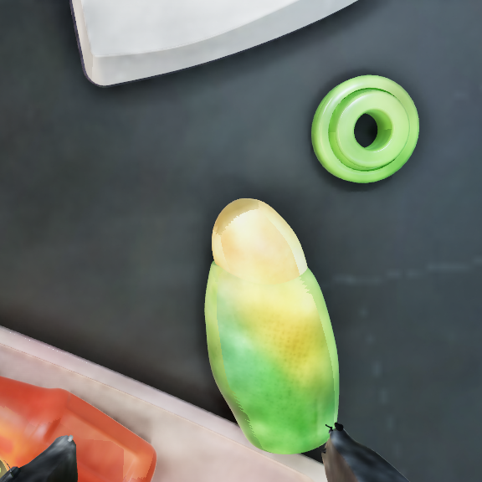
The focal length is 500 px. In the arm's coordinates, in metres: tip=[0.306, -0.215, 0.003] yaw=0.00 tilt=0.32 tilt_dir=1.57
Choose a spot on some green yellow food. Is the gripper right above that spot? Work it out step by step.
Green yellow food: at (289, 370)
Where the gripper would land: (200, 345)
Error right in the image ≈ 0.026 m
Error up in the image ≈ 0.008 m (as if seen from straight overhead; perspective puts the point's pixel below the landing spot)
Image right, in the arm's axes = (cos(yaw), sin(yaw)) = (cos(0.00), sin(0.00)) = (1.000, 0.000)
Image up, in the arm's axes = (-sin(yaw), cos(yaw)) = (0.000, 1.000)
Move = error right × image right + error up × image up = 0.026 × (1.000, 0.000) + 0.008 × (0.000, 1.000) = (0.026, 0.008) m
New position = tip + move = (0.306, -0.215) + (0.026, 0.008) = (0.332, -0.207) m
Length of the move = √(0.026² + 0.008²) = 0.027 m
Lined up (within 0.02 m)? 0.027 ≥ 0.02, so no
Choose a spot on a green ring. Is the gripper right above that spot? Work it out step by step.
Green ring: at (378, 162)
Where the gripper would land: (200, 345)
Error right in the image ≈ 0.057 m
Error up in the image ≈ 0.069 m
Image right, in the arm's axes = (cos(yaw), sin(yaw)) = (cos(0.00), sin(0.00)) = (1.000, 0.000)
Image up, in the arm's axes = (-sin(yaw), cos(yaw)) = (0.000, 1.000)
Move = error right × image right + error up × image up = 0.057 × (1.000, 0.000) + 0.069 × (0.000, 1.000) = (0.057, 0.069) m
New position = tip + move = (0.306, -0.215) + (0.057, 0.069) = (0.363, -0.146) m
Length of the move = √(0.057² + 0.069²) = 0.089 m
Lined up (within 0.02 m)? 0.089 ≥ 0.02, so no
